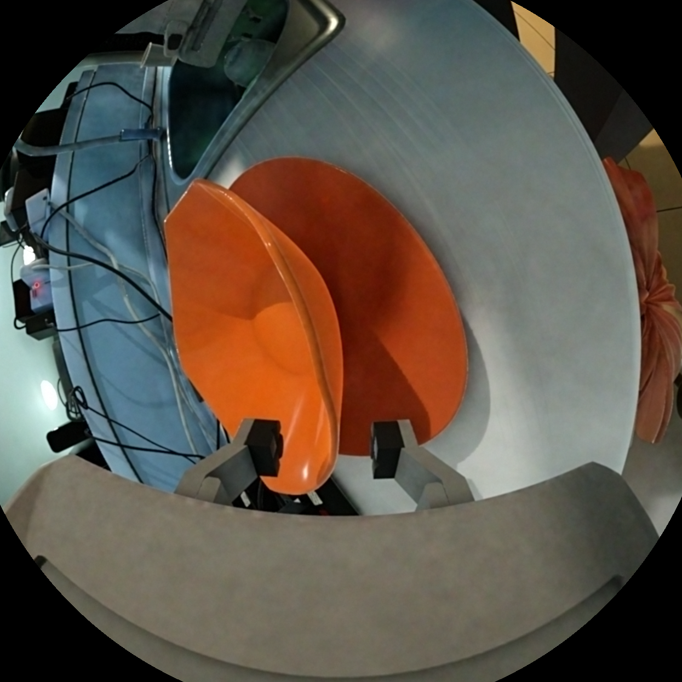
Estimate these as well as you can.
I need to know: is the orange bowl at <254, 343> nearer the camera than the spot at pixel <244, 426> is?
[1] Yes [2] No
[2] No
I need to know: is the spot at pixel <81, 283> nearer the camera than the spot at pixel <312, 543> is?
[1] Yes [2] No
[2] No
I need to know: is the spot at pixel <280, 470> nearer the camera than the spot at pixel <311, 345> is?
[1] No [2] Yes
[1] No
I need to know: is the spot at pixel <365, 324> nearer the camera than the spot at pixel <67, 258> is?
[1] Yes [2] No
[1] Yes
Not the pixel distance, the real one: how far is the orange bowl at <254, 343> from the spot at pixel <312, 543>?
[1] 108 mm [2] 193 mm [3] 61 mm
[2] 193 mm
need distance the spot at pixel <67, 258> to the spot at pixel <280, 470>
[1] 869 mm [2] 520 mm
[2] 520 mm
